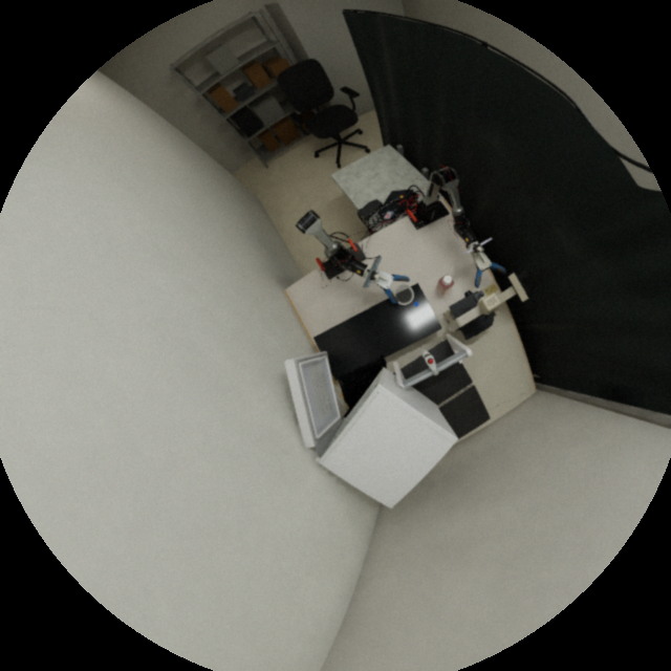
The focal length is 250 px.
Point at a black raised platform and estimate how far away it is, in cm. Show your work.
Position in the image: (409, 326)
Edge pixels: (365, 310), (389, 355)
Size in the image = √((389 - 365)² + (355 - 310)²) = 51 px
Real size ≈ 23.6 cm
Depth = focal length · real size / size in the image = 250 · 23.6 / 51 = 115.7 cm
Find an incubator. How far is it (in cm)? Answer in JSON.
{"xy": [365, 449], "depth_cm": 69.2}
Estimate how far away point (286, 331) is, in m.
1.16
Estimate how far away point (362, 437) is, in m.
0.69
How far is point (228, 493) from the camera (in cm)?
39.5
